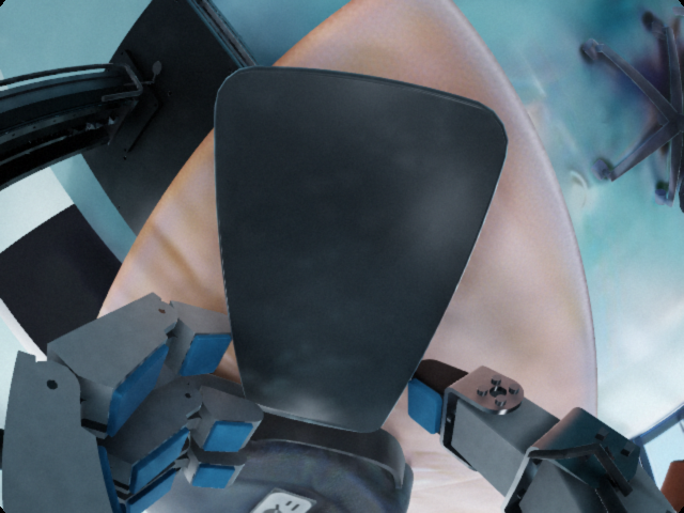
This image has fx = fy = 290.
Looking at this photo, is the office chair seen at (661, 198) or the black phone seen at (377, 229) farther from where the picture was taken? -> the office chair
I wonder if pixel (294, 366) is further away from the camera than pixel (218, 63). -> no
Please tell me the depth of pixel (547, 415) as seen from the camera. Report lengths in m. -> about 0.068 m
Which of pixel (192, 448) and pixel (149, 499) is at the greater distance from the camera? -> pixel (192, 448)
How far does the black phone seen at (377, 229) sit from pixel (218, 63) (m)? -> about 0.533 m
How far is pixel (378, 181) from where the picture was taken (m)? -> about 0.068 m
